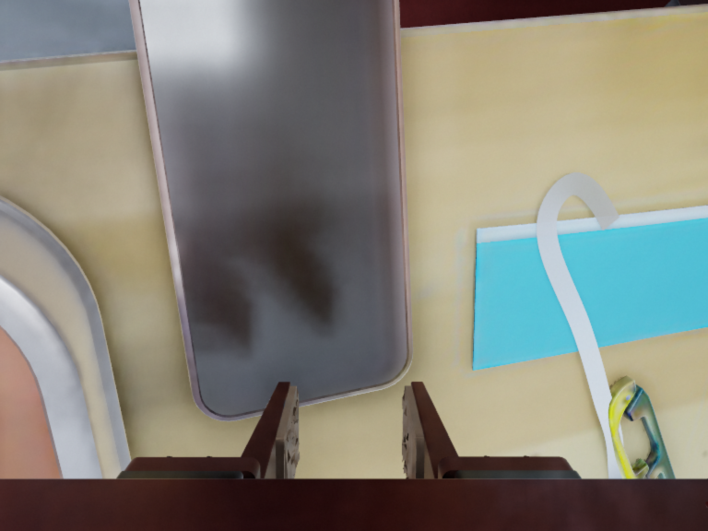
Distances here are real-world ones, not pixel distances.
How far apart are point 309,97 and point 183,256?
0.208 feet

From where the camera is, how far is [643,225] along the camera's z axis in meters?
0.282

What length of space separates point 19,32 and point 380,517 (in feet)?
2.956

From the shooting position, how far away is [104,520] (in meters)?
0.111

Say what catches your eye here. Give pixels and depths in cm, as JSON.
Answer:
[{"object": "long turquoise strip", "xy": [652, 296], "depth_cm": 29.4}]

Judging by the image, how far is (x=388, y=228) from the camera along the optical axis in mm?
239

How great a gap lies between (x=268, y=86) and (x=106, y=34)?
0.759 meters

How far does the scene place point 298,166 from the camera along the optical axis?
0.223 meters

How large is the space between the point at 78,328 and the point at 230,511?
106 millimetres

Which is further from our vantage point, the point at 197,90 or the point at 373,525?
the point at 197,90

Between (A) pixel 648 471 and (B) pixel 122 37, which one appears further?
(B) pixel 122 37

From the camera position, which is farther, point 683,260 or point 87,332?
point 683,260

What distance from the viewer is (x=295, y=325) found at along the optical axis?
239 mm

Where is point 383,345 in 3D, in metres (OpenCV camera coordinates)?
(0.010, 0.029, 0.252)

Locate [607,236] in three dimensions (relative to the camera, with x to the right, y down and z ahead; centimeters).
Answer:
(10.0, -1.1, 27.8)

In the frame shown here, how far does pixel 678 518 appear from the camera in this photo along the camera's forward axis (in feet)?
0.365

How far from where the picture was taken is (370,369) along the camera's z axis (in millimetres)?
253

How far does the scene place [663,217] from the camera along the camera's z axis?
11.16 inches
